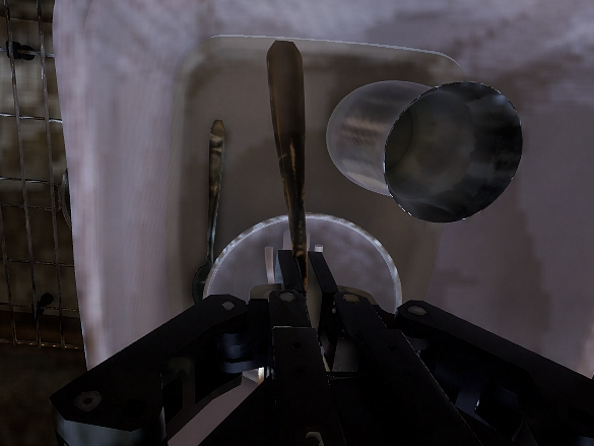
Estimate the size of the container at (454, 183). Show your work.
Physical span ≈ 13.0 cm
Opposite edges: (332, 150), (521, 152)
Span in pixels = √((521 - 332)² + (152 - 150)²) = 189 px
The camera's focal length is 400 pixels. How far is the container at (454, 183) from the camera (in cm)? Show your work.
Depth = focal length × physical span / span in pixels = 400 × 13.0 / 189 = 27.5 cm
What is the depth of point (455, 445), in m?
0.071
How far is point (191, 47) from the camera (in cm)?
30.3
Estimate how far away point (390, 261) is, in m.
0.342
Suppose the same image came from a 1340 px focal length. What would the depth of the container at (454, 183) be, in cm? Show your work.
Depth = focal length × physical span / span in pixels = 1340 × 13.0 / 189 = 92.2 cm
